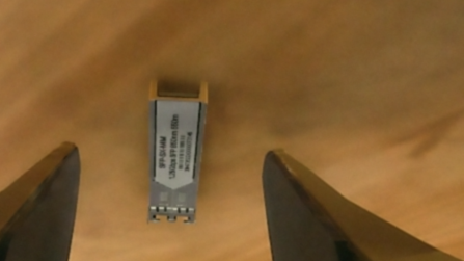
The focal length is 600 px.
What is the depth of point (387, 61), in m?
0.134
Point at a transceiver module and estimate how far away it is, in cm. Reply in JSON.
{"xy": [185, 149], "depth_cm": 14.8}
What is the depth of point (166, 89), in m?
0.145
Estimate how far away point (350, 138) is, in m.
0.156
